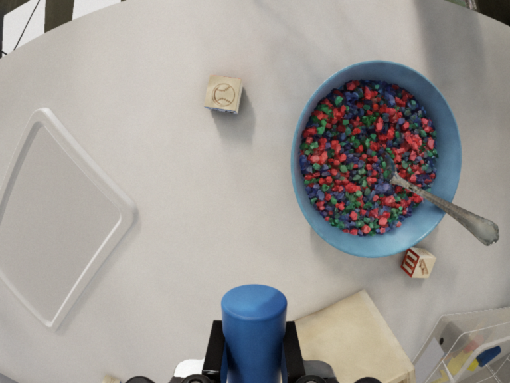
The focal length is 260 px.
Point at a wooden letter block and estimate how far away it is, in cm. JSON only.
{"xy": [414, 264], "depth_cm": 26.9}
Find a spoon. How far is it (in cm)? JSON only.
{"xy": [490, 231], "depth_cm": 18.7}
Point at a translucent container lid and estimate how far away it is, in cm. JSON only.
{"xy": [72, 181], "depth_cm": 26.5}
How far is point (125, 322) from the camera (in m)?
0.32
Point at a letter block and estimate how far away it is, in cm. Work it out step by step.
Position in the image: (231, 88)
Opposite edges: (206, 91), (240, 96)
Span in the image = √((240 − 206)² + (96 − 91)²) = 34 px
Real span ≈ 3.1 cm
Distance = focal length × real span / span in the image = 260 × 3.1 / 34 = 23.7 cm
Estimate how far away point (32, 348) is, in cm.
34.6
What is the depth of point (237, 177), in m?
0.27
